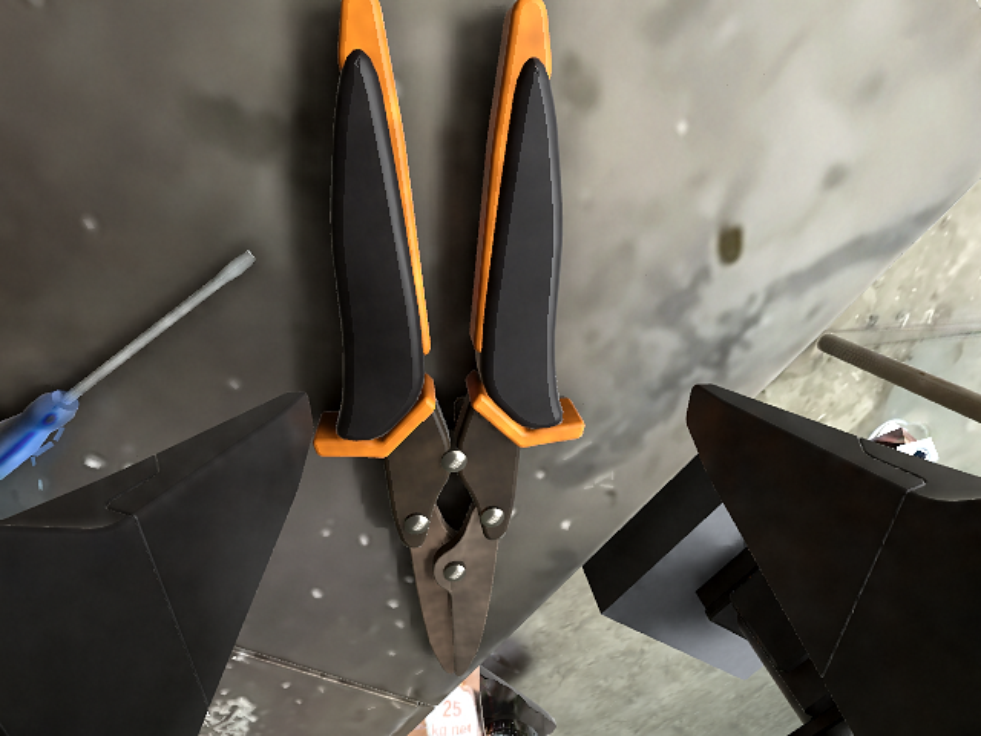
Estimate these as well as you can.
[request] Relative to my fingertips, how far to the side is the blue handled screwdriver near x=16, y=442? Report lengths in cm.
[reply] Left by 16 cm.
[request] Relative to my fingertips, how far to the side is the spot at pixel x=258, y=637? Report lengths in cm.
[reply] Left by 11 cm.
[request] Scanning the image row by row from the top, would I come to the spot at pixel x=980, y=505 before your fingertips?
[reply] No.
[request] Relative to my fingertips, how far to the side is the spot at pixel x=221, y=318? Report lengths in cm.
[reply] Left by 9 cm.
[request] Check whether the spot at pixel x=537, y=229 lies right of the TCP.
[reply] Yes.
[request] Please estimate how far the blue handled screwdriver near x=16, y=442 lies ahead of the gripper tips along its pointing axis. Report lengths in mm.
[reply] 51 mm.
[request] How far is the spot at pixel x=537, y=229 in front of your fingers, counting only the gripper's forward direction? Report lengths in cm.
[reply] 6 cm.
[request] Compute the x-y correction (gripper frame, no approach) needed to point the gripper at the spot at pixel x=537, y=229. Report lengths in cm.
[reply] Right by 1 cm / up by 3 cm.
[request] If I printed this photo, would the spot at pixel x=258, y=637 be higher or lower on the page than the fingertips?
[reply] Lower.
